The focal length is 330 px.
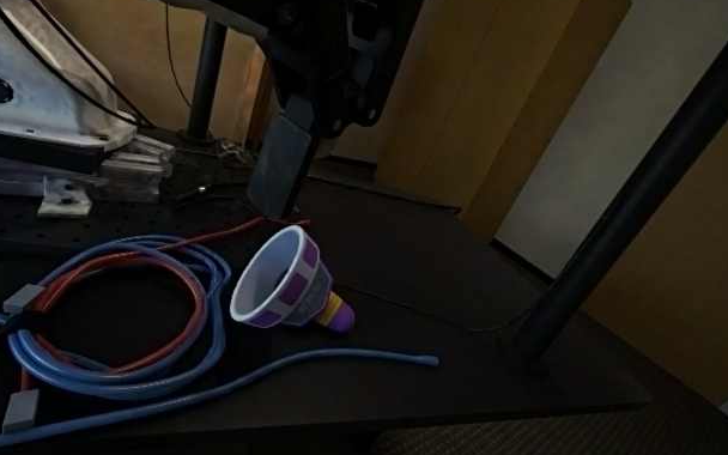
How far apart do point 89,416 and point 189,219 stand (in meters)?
0.230

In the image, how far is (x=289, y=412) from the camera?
0.833 feet

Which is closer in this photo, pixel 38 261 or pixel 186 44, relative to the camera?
pixel 38 261

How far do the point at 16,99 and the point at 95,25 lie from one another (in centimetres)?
115.1

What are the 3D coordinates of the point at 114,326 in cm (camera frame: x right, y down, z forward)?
(-19.3, 7.5, 25.8)

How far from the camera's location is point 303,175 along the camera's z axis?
12.3 centimetres

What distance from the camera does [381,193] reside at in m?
0.769

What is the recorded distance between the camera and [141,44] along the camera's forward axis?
1.188 metres

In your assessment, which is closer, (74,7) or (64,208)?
(64,208)

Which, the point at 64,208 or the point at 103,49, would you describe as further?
the point at 103,49

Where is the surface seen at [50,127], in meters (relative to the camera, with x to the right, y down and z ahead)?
(-0.309, -0.099, 0.320)

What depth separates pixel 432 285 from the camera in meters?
0.503

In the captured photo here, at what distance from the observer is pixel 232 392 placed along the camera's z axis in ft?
0.822

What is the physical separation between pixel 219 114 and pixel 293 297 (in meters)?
1.453

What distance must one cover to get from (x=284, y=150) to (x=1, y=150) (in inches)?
13.57

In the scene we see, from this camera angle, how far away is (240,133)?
1511 mm

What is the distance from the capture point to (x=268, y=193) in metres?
0.130
